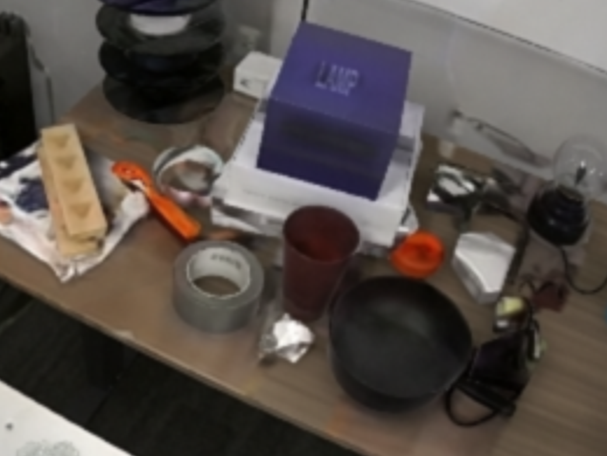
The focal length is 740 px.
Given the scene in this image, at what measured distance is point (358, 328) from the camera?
92.3cm

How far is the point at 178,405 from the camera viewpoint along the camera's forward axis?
160.8 centimetres

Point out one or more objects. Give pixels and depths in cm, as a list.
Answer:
- filament spool (143,38): 105.3 cm
- purple box (337,115): 80.4 cm

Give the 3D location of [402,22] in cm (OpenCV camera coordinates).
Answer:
(16.8, -33.3, 118.2)

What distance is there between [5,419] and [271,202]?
410 mm

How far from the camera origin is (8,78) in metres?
1.500

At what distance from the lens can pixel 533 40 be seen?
43.43 inches

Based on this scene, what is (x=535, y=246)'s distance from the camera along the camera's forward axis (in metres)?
1.074

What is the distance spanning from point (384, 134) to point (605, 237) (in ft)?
1.677

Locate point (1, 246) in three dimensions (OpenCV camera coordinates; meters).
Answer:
(-0.396, 0.028, 0.918)

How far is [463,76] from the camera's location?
1206 millimetres

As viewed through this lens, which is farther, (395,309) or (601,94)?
(601,94)

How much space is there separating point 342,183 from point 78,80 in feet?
3.003

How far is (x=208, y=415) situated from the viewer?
1606mm

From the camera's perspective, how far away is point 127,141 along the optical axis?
109.5cm

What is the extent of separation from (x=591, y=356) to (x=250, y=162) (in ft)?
1.720
